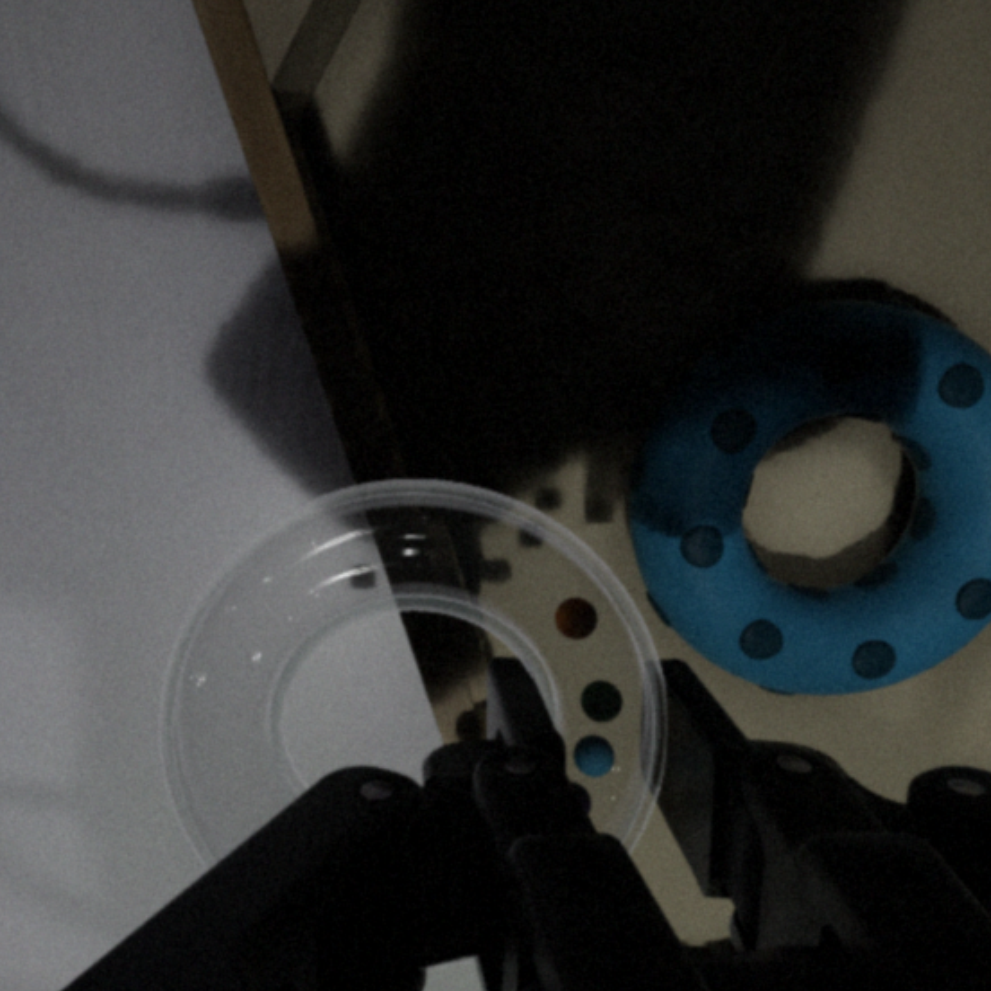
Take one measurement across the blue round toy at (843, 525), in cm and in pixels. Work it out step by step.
True span: about 9.2 cm
Endpoints: (790, 308), (884, 687)
Span in the image = sqrt((884 - 790)^2 + (687 - 308)^2) = 390 px
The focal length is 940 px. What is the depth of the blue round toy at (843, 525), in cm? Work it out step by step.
Depth = focal length * true span / span in the image = 940 * 9.2 / 390 = 22.2 cm
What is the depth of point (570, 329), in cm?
23.4
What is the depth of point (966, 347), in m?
0.210
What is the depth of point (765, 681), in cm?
22.8
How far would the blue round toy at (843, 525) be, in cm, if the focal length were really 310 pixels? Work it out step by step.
Depth = focal length * true span / span in the image = 310 * 9.2 / 390 = 7.3 cm
